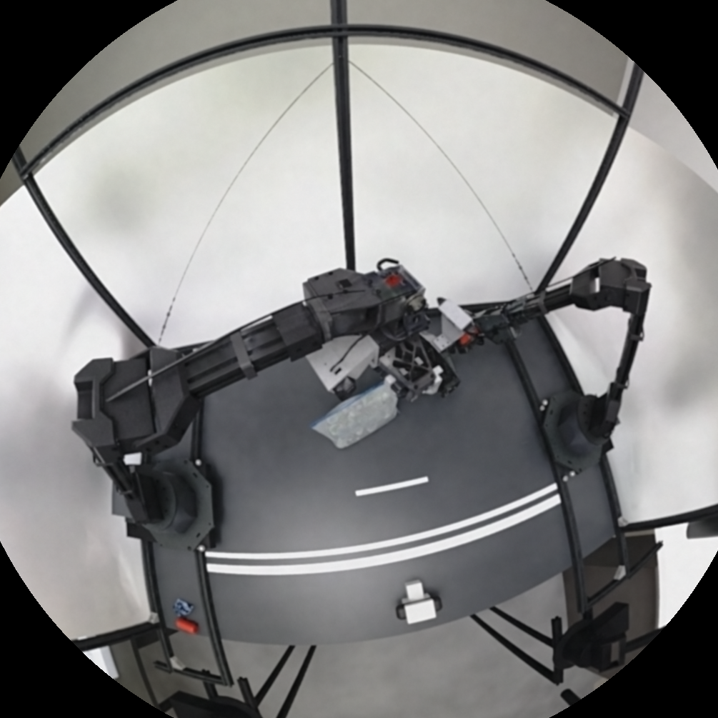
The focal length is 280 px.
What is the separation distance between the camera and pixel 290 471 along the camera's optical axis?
54.3 cm

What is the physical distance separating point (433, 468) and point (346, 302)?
0.434m

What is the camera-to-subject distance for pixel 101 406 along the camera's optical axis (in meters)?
0.168

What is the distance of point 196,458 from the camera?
53.1cm

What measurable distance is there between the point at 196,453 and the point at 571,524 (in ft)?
2.873

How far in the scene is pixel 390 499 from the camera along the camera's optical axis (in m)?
0.510

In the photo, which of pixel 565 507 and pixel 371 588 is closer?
pixel 371 588

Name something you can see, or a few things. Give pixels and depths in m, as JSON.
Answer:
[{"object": "clear resealable bag", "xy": [351, 414], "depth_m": 0.485}]

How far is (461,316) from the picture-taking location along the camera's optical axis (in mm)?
430

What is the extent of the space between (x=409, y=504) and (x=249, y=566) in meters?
0.360

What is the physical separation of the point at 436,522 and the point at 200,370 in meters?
0.507

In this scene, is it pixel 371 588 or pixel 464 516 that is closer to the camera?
pixel 371 588

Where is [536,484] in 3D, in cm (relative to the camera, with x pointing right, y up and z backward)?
(40.5, -28.7, -50.0)

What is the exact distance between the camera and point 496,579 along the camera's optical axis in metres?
0.401

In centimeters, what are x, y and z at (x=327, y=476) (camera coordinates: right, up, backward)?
(-6.5, -24.3, -53.8)

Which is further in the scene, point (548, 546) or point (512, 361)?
point (512, 361)

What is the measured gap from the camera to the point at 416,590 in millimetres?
389

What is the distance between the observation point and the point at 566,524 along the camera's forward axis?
436 millimetres
